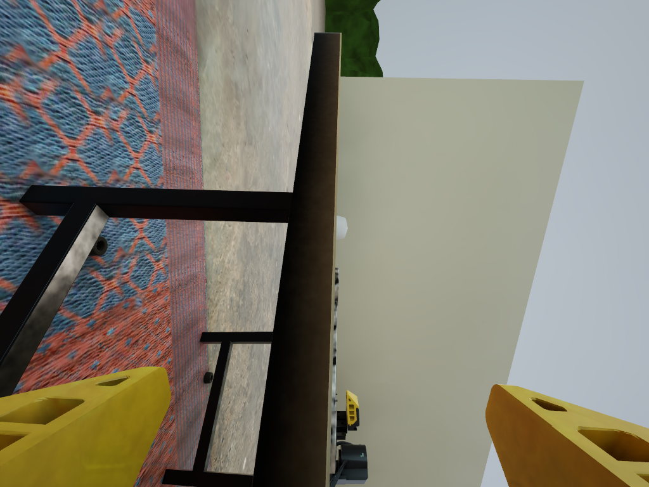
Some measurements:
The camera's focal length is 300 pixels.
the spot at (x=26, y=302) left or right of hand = left
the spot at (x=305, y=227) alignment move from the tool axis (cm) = 1 to the left, 3 up
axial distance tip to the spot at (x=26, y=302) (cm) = 11
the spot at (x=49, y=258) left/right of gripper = left
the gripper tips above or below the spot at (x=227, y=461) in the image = above
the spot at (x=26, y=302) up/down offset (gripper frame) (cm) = 5 down
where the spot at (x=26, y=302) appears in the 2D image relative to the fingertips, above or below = above
